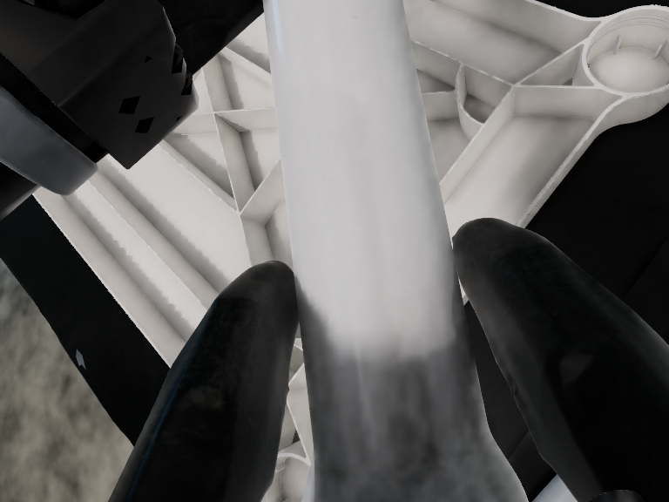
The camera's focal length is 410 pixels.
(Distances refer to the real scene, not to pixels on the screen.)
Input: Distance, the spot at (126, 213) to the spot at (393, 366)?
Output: 0.384 meters
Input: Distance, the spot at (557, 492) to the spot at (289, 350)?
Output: 0.208 meters
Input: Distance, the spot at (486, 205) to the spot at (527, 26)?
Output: 0.132 meters
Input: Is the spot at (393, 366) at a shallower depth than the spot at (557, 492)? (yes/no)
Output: yes
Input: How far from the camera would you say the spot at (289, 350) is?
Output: 0.096 meters
